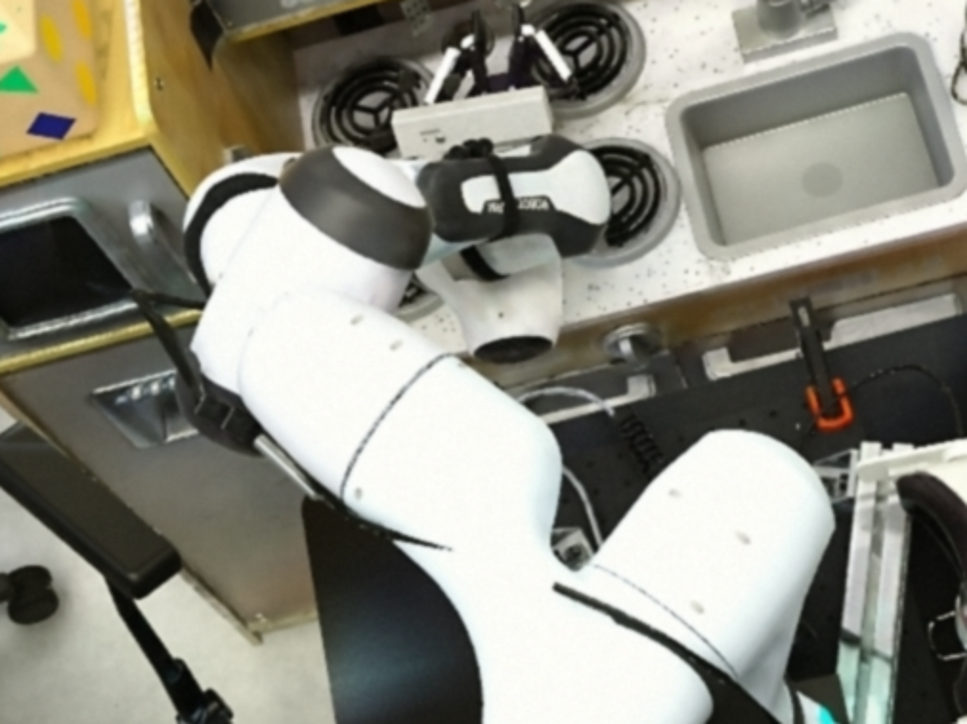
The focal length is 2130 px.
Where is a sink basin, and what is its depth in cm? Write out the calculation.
Location: (818, 127)
Opposite edges: (680, 186), (951, 108)
Apparent size = √((951 - 680)² + (186 - 108)²) = 282 px
True size ≈ 25.5 cm
Distance = focal length × true size / apparent size = 2130 × 25.5 / 282 = 192.6 cm
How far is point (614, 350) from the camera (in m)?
1.979
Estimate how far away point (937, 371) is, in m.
1.686
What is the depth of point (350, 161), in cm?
133.3
